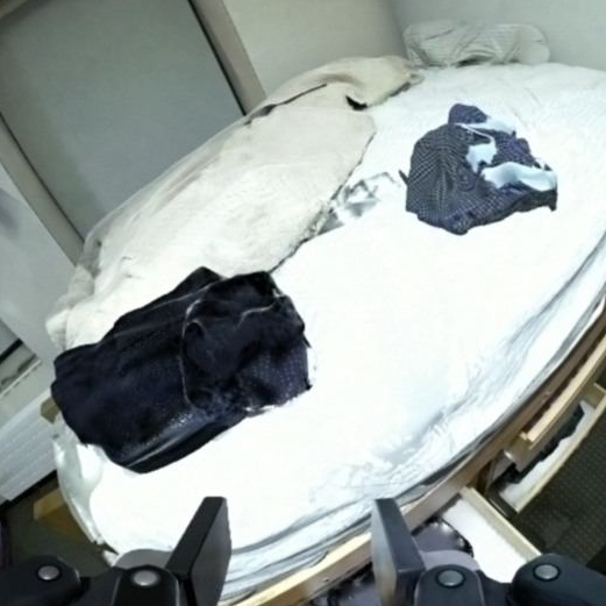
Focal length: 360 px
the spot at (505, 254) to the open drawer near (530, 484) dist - 1.130 m
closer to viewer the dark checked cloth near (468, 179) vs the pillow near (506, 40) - the dark checked cloth
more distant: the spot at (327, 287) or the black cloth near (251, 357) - the spot at (327, 287)
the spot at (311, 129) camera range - 0.917 m
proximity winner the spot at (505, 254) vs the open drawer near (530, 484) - the spot at (505, 254)
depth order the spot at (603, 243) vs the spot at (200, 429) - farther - the spot at (603, 243)
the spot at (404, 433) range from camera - 0.347 m
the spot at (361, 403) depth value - 0.370 m
